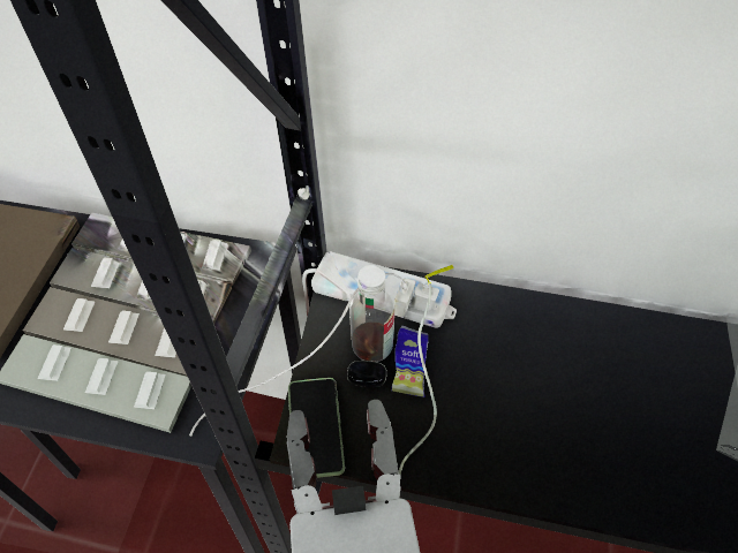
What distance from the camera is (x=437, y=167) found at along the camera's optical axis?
111.8 cm

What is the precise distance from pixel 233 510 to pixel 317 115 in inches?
28.72

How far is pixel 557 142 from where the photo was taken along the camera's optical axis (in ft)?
3.336

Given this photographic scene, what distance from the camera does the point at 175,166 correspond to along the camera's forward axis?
50.45 inches

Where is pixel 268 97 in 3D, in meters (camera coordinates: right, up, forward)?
(-0.127, 0.226, 0.880)

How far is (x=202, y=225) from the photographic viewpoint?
1.407m

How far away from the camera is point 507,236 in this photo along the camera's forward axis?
1.205 metres

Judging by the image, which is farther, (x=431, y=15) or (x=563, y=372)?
(x=563, y=372)

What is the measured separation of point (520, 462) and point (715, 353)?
0.400 metres

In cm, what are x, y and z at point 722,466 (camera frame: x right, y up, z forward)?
(53.5, -28.7, 105.2)

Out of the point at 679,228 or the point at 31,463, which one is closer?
the point at 679,228

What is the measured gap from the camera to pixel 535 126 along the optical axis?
3.293 ft

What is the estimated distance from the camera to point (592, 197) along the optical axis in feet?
3.559

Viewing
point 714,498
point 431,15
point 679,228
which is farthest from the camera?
point 679,228

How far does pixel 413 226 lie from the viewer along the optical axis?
4.089ft

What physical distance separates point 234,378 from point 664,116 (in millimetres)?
681

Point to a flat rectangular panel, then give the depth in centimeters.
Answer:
(121, 340), 116.9 centimeters

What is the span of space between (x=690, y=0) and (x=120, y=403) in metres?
0.973
